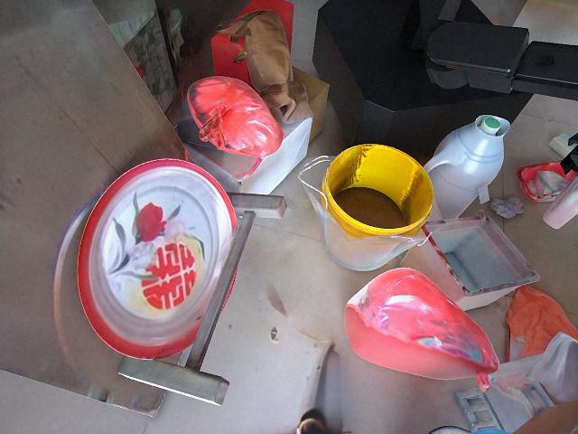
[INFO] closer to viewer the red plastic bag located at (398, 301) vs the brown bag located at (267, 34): the red plastic bag
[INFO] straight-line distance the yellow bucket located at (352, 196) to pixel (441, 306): 41.8 cm
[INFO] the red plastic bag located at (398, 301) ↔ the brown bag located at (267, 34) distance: 77.7 cm
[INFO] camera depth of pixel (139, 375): 70.3 cm
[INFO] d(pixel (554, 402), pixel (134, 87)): 92.6 cm
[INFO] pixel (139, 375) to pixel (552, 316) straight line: 99.7 cm
